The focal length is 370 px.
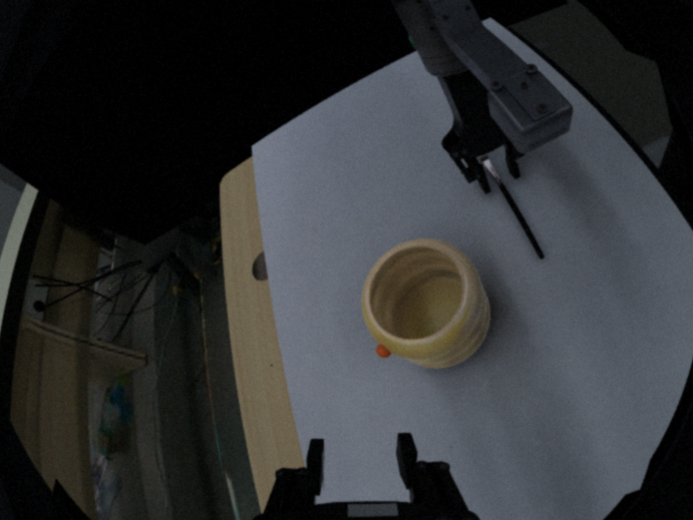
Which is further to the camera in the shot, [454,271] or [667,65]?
[454,271]

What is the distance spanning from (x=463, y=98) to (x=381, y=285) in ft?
0.618

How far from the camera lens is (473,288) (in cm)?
26.7

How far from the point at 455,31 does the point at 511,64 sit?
0.053 m

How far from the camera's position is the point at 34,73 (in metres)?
0.010

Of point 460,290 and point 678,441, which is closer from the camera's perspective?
point 678,441

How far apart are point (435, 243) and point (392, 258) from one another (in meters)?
0.051

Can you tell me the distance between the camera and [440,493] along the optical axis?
0.151 meters

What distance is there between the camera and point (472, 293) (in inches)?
10.46

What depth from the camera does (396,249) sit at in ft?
1.005

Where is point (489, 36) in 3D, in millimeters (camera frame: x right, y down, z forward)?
(101, -158, 212)

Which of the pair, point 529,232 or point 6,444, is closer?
point 6,444

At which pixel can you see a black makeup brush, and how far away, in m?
(539,250), 0.336 m

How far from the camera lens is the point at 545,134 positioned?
0.633 feet

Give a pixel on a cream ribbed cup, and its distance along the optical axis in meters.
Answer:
(399, 305), 0.386 meters

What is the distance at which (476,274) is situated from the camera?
277mm

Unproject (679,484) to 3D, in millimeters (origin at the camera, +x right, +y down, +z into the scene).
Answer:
(15, 10, 9)

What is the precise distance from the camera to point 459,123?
0.324m

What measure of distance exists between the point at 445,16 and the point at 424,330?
0.952ft
